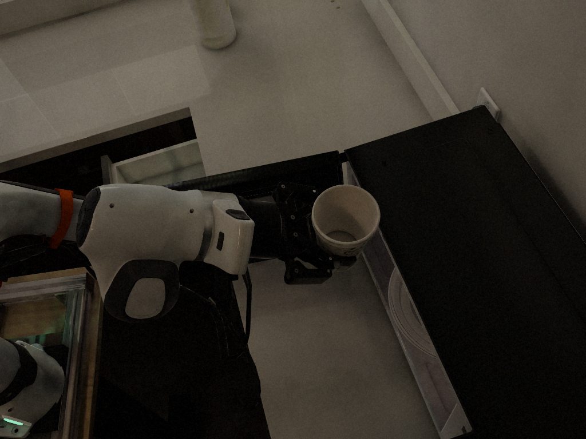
Let me know the depth of the white cylinder near (218, 34). Answer: 1.559 m
What's the 3D distance the paper cup near (344, 222) to the white cylinder near (218, 34)? Answer: 1.008 m
How distant is the point at (244, 308) from the point at (126, 144)? Answer: 0.704 m
Which one is closer to the lens, the paper cup near (344, 222) or the point at (15, 303), in this image? Answer: the paper cup near (344, 222)
